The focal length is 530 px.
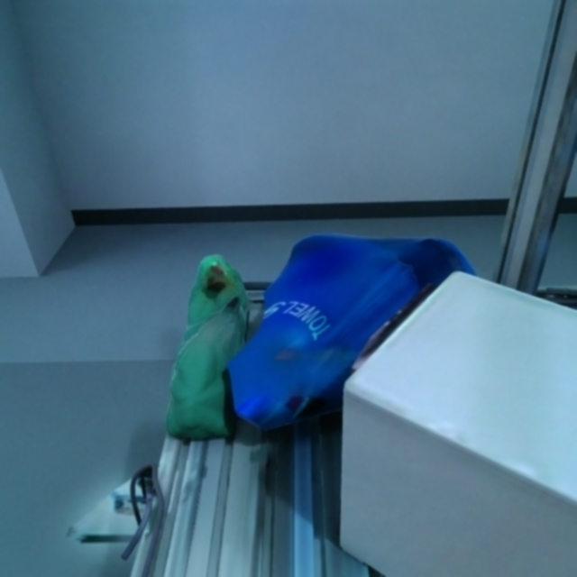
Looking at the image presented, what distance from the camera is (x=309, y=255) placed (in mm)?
605

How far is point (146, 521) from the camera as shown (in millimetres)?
476

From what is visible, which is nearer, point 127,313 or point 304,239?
point 304,239

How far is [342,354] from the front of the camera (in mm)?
529

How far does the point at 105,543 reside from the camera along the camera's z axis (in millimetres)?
1254

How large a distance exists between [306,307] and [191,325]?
15.5cm

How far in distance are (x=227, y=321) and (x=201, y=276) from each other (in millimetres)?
103

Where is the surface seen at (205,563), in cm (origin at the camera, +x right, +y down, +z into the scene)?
(-7.0, 23.0, 44.8)

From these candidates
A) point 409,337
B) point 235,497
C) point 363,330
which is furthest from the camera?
point 363,330

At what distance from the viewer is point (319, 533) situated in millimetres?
480

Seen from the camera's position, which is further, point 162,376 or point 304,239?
point 162,376

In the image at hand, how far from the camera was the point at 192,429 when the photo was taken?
0.53m

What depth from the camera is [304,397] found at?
0.51 metres

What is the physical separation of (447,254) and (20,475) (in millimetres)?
1333

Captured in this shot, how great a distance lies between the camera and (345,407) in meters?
0.35

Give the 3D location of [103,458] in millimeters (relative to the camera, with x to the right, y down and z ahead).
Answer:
(-504, 463, 1455)

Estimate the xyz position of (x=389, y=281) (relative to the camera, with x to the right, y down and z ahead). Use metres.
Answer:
(0.104, -0.007, 0.550)

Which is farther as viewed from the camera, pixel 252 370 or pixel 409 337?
pixel 252 370

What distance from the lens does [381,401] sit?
32.6cm

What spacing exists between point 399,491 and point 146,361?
5.001 ft

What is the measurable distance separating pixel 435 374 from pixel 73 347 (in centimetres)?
172.8

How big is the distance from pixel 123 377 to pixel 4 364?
0.43 meters

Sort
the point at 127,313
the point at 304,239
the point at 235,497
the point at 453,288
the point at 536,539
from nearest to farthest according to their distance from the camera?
the point at 536,539, the point at 453,288, the point at 235,497, the point at 304,239, the point at 127,313
